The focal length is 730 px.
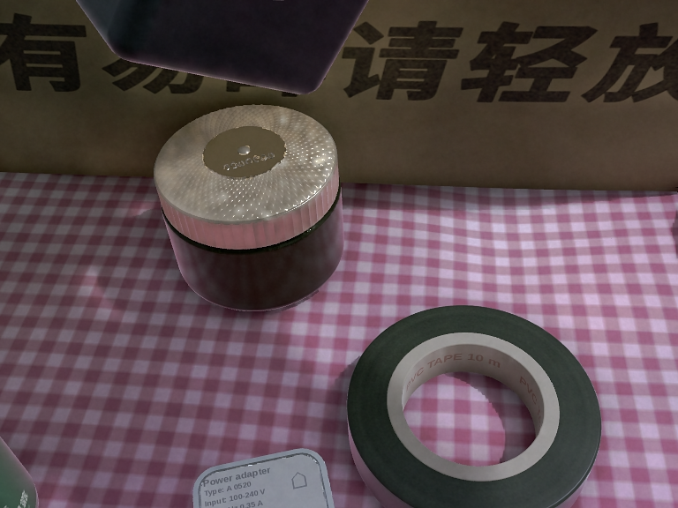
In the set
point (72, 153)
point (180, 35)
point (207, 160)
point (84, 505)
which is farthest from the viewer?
point (72, 153)

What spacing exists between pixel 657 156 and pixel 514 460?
0.124m

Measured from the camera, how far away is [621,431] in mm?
190

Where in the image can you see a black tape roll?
[405,468]

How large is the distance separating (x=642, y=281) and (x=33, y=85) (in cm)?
20.6

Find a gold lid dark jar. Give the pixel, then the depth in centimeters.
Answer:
(291, 260), 20.9 centimeters

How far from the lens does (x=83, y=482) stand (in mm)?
187

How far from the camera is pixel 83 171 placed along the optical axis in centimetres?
27.1

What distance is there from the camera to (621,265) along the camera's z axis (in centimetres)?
22.9

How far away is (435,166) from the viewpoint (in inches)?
9.91

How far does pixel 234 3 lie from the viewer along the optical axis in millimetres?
106

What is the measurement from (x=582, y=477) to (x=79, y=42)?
189mm

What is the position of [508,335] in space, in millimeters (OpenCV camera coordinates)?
(46, 22, 197)

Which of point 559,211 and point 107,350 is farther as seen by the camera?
point 559,211

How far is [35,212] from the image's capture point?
26.0 centimetres

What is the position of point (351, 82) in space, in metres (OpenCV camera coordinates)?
(0.004, -0.054, 0.228)

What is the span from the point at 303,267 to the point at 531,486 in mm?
87

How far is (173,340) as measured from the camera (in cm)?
21.8

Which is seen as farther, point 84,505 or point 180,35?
point 84,505
